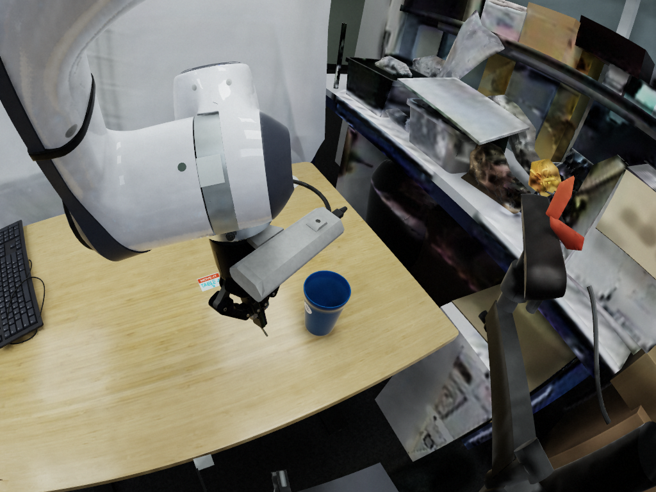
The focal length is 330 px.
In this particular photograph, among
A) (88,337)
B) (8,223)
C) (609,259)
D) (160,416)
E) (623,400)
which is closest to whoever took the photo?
(160,416)

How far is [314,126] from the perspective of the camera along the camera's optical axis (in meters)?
1.445

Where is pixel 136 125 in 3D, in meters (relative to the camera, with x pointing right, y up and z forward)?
(-0.701, 0.440, 1.030)

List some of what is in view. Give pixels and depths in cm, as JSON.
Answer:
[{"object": "blue cup", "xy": [319, 287], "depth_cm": 64.0}]

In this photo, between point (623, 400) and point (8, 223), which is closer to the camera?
point (623, 400)

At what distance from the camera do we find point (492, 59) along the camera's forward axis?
1.251 meters

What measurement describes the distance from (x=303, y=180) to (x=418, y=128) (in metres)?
0.437

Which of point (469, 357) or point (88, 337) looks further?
point (469, 357)

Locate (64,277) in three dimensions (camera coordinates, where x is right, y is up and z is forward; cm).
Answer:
(-63.4, -7.6, 62.6)

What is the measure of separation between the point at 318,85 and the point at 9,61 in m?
1.374

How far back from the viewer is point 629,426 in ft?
1.852

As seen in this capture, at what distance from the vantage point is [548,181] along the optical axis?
0.746 m

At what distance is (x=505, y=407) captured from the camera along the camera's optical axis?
0.192 m

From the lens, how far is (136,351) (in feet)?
1.799

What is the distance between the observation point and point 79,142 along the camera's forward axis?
0.437ft

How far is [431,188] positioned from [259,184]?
3.094ft

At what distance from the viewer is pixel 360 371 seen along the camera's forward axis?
604mm

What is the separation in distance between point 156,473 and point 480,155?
5.047 feet
